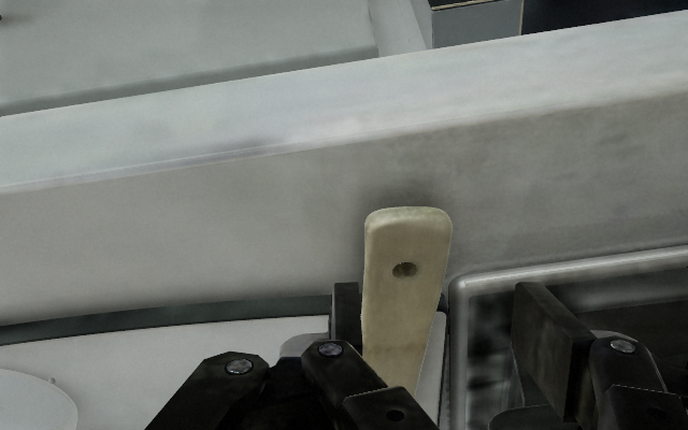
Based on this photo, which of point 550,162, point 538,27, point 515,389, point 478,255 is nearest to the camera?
point 550,162

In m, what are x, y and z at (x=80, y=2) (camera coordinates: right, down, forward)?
(-0.139, -0.112, 0.300)

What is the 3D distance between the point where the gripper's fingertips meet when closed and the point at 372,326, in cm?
3.3

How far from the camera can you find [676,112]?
0.534 ft

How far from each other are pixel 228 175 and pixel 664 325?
0.23 metres

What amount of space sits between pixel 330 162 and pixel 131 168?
0.06 meters

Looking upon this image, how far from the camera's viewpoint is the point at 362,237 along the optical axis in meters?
0.19

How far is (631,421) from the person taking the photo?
0.301ft

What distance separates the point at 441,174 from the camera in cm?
17.4

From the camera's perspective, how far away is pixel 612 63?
0.553ft

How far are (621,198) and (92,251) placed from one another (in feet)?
0.57

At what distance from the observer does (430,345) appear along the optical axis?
0.22 m

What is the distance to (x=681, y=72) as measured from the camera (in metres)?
0.16

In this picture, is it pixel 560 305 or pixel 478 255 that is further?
pixel 478 255

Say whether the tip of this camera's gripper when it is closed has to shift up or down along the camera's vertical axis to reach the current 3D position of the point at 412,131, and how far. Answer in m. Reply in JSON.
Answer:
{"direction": "up", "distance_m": 0.051}

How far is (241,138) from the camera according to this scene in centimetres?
16.7

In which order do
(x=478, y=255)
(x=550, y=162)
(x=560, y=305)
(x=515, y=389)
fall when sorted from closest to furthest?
1. (x=560, y=305)
2. (x=550, y=162)
3. (x=478, y=255)
4. (x=515, y=389)

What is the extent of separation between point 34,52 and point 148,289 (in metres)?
0.14

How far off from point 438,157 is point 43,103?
168mm

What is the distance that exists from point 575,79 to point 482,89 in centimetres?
2.7

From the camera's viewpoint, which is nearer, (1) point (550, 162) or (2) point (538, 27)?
(1) point (550, 162)

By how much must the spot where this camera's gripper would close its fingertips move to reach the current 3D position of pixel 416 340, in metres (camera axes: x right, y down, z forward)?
(-0.001, 0.017, 0.034)

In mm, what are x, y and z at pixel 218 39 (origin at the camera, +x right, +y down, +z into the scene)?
(-54, -76, 247)

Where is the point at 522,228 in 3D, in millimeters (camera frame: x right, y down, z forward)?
(61, 5, 193)

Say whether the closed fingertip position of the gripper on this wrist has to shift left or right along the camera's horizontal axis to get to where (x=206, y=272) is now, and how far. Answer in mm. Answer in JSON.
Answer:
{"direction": "left", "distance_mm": 75}

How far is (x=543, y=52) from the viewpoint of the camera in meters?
0.18

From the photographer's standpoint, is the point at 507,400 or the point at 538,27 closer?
the point at 538,27
